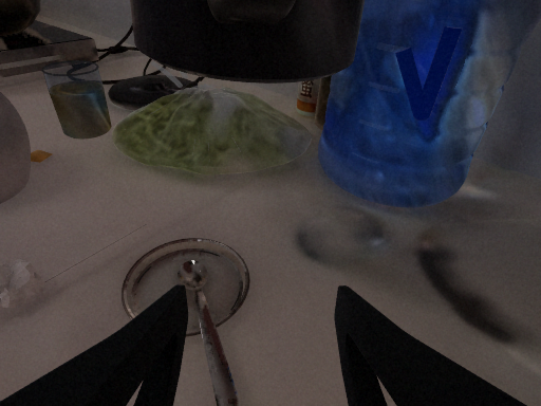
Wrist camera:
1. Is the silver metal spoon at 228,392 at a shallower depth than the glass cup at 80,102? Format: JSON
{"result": true}
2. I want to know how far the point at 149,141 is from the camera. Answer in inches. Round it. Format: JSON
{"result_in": 17}
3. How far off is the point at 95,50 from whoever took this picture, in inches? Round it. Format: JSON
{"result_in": 29}
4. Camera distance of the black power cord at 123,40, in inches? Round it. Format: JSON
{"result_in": 31}
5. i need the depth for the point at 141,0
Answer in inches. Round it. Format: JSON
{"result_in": 8}
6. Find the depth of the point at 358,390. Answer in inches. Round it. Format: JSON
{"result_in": 4}
